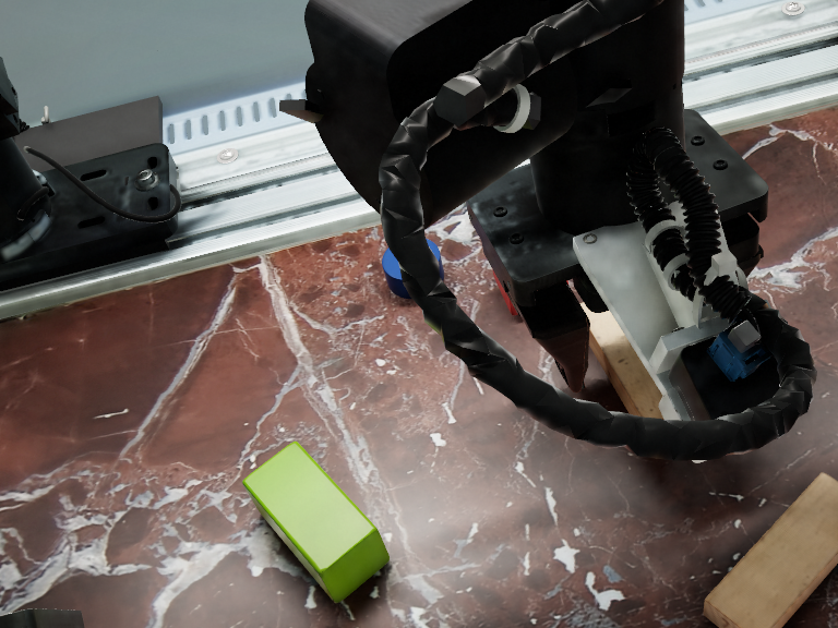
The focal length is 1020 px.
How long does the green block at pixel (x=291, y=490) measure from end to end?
6.6 centimetres
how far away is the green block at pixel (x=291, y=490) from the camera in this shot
42.9 centimetres
